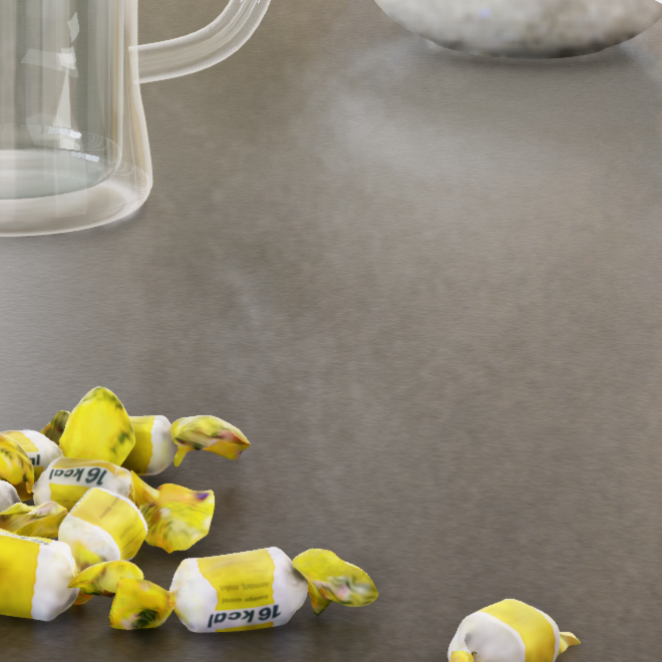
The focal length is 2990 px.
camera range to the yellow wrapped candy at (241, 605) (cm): 61.3
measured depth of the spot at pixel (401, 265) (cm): 88.4
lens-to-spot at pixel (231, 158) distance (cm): 100.4
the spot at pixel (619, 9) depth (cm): 114.5
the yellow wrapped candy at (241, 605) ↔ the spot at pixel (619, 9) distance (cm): 57.6
